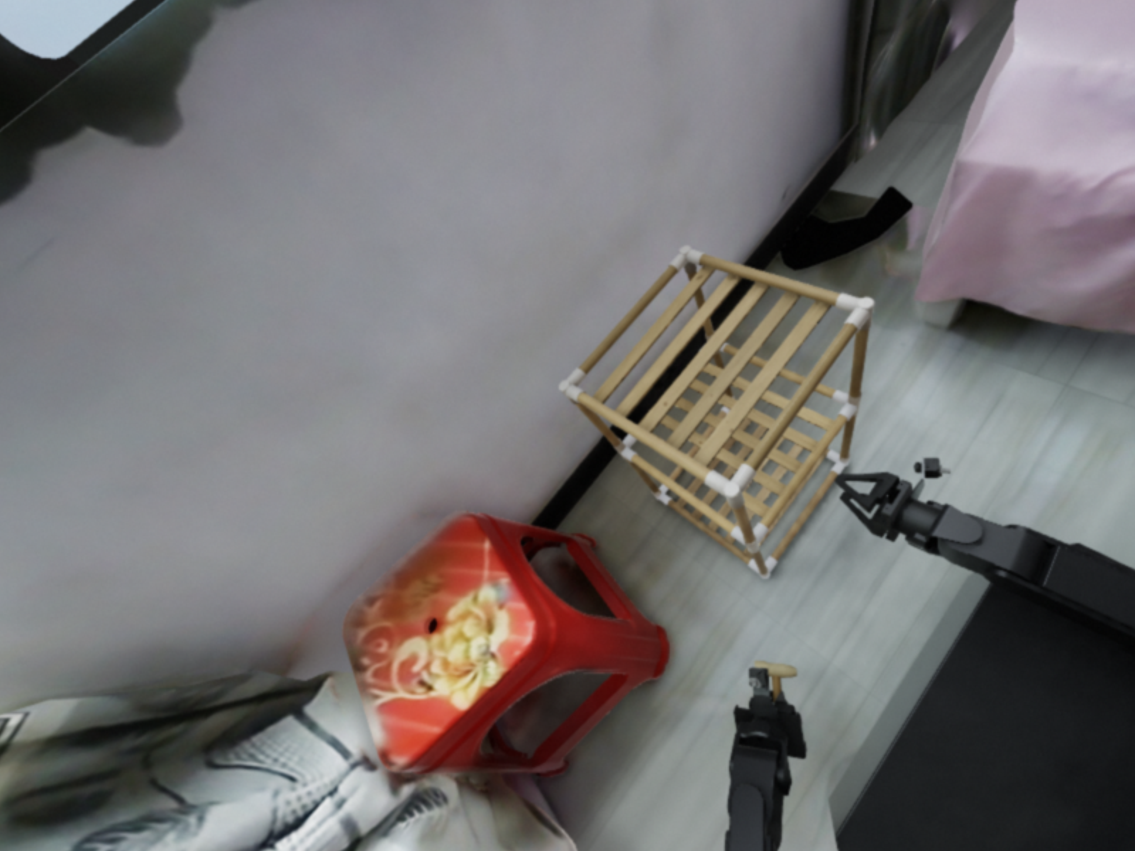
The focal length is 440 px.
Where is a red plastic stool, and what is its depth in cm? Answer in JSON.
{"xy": [433, 637], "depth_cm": 70.0}
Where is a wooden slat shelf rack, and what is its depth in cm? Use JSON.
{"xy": [863, 316], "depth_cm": 59.0}
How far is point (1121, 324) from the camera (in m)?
0.843
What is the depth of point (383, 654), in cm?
71.5
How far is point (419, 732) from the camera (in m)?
0.638
